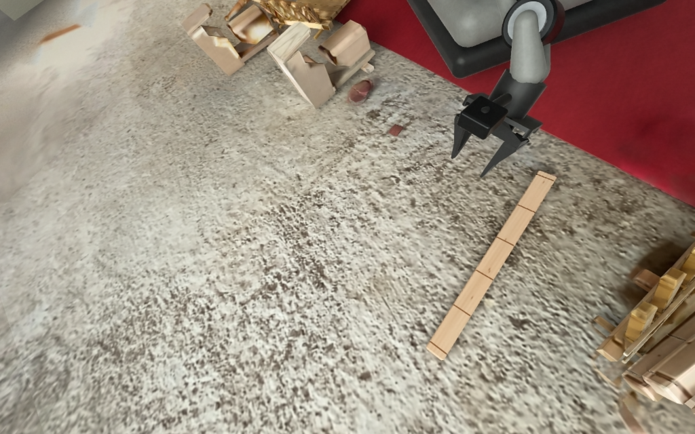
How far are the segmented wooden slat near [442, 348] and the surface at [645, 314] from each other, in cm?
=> 26.8 cm or so.
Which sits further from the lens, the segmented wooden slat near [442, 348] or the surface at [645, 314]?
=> The segmented wooden slat near [442, 348] is farther.
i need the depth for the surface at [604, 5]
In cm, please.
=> 60.3 cm or so.
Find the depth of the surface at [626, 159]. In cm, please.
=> 54.8 cm or so.
